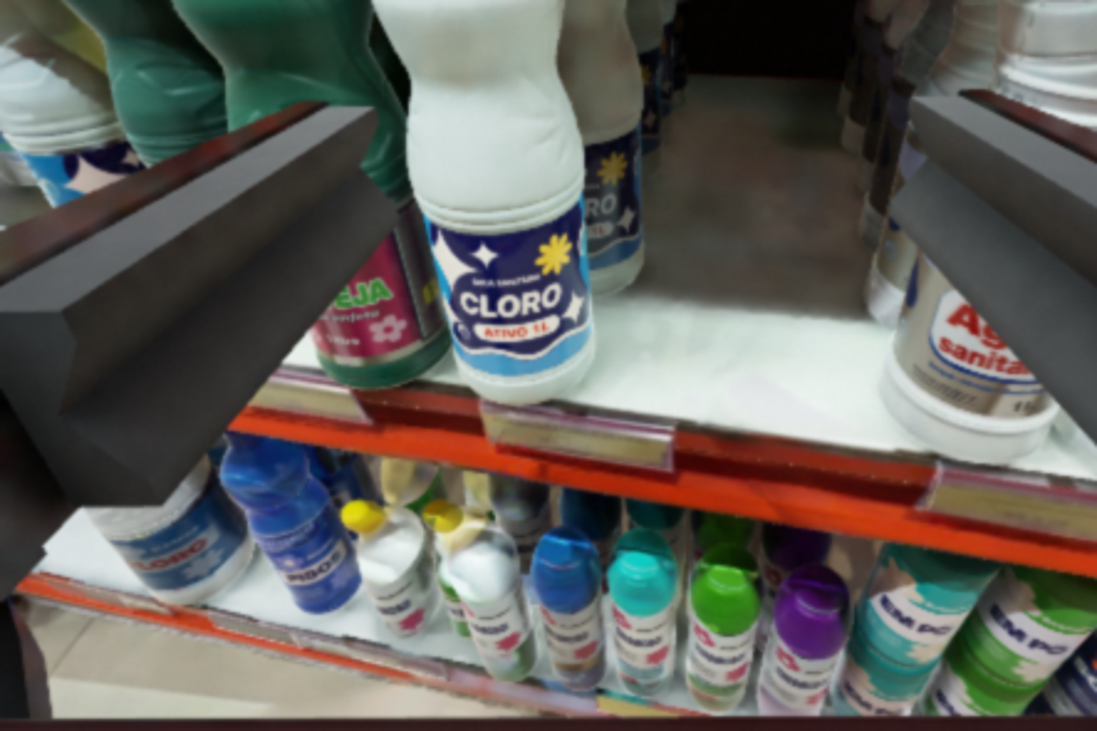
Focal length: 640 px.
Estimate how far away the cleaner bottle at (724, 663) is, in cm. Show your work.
True span ≈ 4.9 cm
Endpoints: (688, 658), (750, 667)
Apparent span = √((750 - 688)² + (667 - 658)²) = 63 px
Distance = focal length · true span / apparent span = 640 · 4.9 / 63 = 49.8 cm
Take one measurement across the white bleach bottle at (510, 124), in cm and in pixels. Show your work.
True span ≈ 7.2 cm
Endpoints: (406, 147), (573, 111)
Apparent span = √((573 - 406)² + (147 - 111)²) = 171 px
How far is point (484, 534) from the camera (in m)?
0.496
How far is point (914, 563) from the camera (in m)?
0.393
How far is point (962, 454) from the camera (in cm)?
30.0
